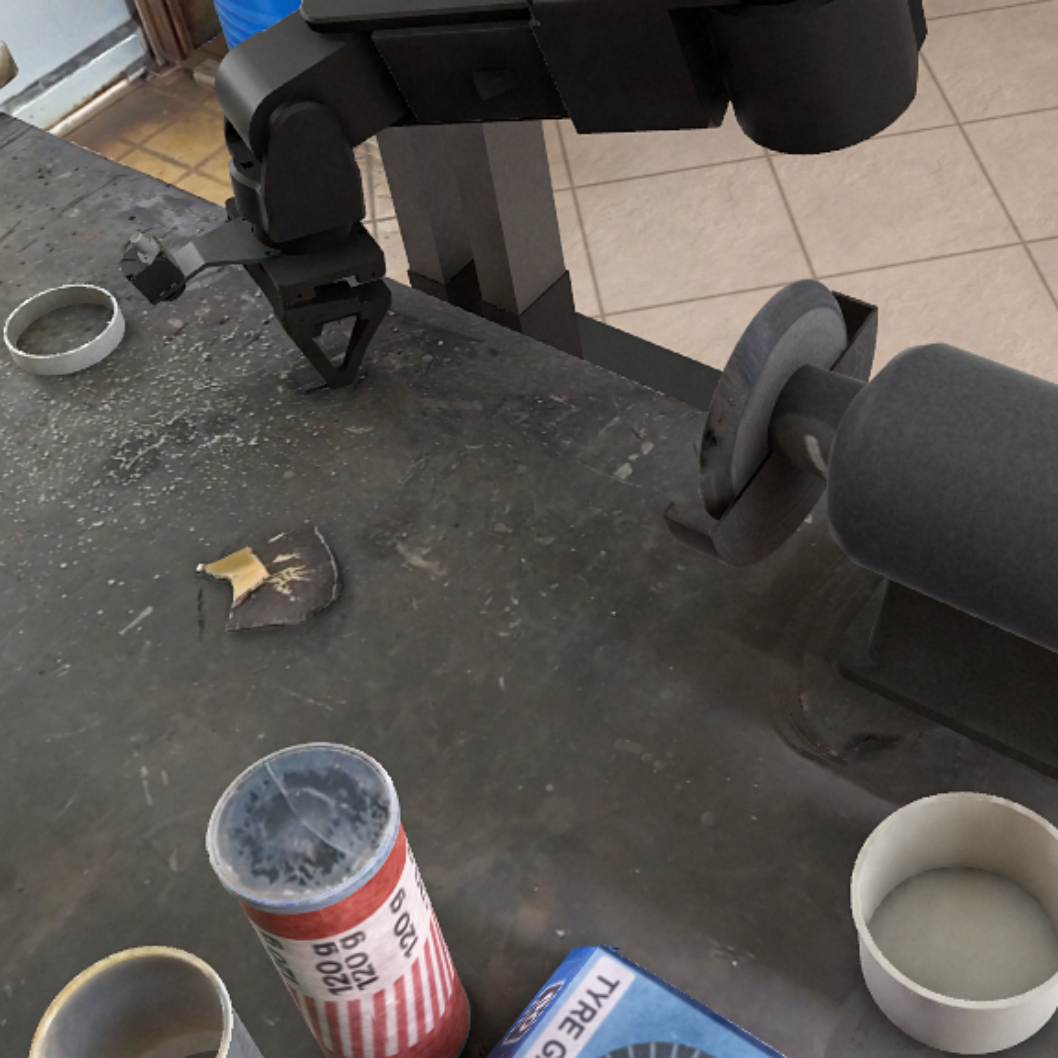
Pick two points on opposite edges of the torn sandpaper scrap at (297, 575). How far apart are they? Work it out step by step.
Actual span ≈ 6.0 cm
Opposite edges: (233, 600), (334, 561)
Span in pixels = √((334 - 233)² + (600 - 561)²) = 108 px
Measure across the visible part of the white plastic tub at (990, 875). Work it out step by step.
Actual span ≈ 11.3 cm
Opposite edges: (906, 1033), (1020, 804)
Span in pixels = √((1020 - 906)² + (1033 - 804)²) = 256 px
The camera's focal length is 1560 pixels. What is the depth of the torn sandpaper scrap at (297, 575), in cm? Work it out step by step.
Depth = focal length · actual span / span in pixels = 1560 · 6.0 / 108 = 86.7 cm
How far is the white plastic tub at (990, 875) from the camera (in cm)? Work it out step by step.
Depth = focal length · actual span / span in pixels = 1560 · 11.3 / 256 = 68.9 cm
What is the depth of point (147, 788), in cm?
81.0
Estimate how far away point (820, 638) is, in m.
0.847
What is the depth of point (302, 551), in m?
0.904
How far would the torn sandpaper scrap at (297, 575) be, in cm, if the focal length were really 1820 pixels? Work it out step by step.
Depth = focal length · actual span / span in pixels = 1820 · 6.0 / 108 = 101.1 cm
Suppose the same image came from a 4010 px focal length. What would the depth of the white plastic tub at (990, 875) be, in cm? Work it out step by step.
Depth = focal length · actual span / span in pixels = 4010 · 11.3 / 256 = 177.0 cm
